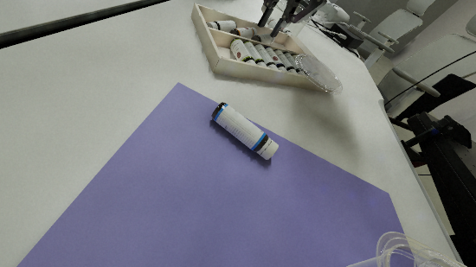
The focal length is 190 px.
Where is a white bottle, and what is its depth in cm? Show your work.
Position in the image: (224, 112)
Opposite edges: (215, 108), (263, 145)
Size in pixels = √((263 − 215)² + (145 − 108)²) = 61 px
Real size ≈ 6.6 cm
Distance from the camera = focal length × real size ÷ size in pixels = 190 × 6.6 ÷ 61 = 20.6 cm
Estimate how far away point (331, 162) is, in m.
0.265
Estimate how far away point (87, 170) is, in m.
0.143
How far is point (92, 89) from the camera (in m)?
0.188
